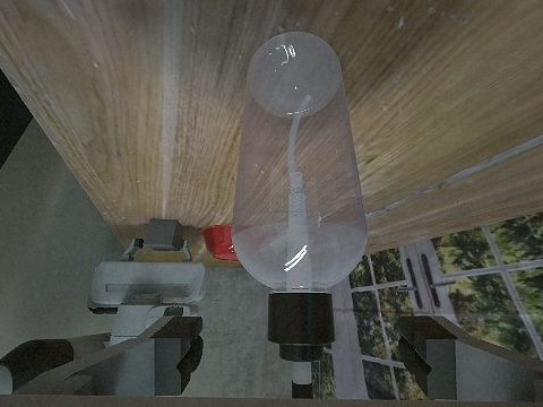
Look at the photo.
From the lens, the dark grey block located at column 163, row 234 is about 45.0 centimeters away.
Seen from the camera, point column 304, row 311 lies at a depth of 8.9 centimeters.
The range from the camera to the clear dispenser bottle located at column 304, row 216 is 8.6 centimeters.
From where the picture was taken, point column 517, row 335 is about 38.6 centimeters away.
